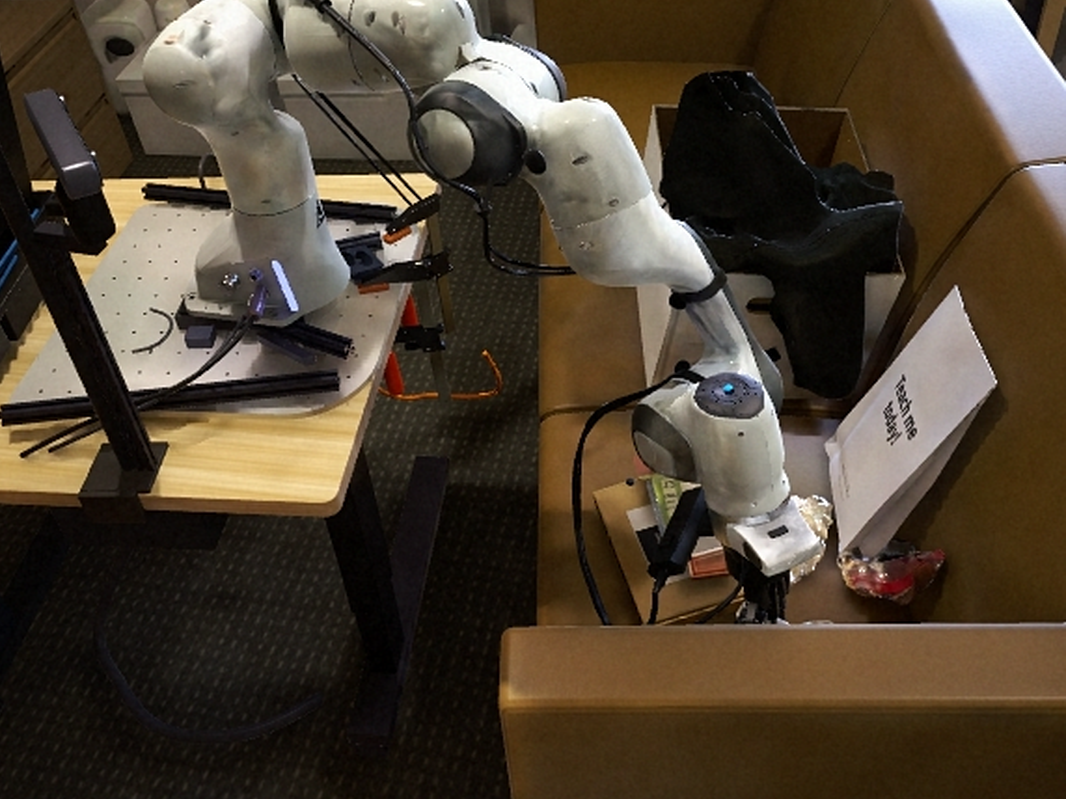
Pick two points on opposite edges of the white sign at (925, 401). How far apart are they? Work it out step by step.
Physical size ≈ 30.0 cm
Edge pixels: (836, 519), (976, 335)
Size in the image = √((976 - 836)² + (519 - 335)²) = 231 px
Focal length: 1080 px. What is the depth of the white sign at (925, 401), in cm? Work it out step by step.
Distance from the camera = focal length × physical size / size in the image = 1080 × 30.0 / 231 = 140.3 cm
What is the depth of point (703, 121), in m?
1.47
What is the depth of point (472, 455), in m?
2.26
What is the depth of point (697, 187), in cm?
150.6
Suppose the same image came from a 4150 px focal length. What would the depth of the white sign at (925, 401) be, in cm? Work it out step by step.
Distance from the camera = focal length × physical size / size in the image = 4150 × 30.0 / 231 = 539.0 cm
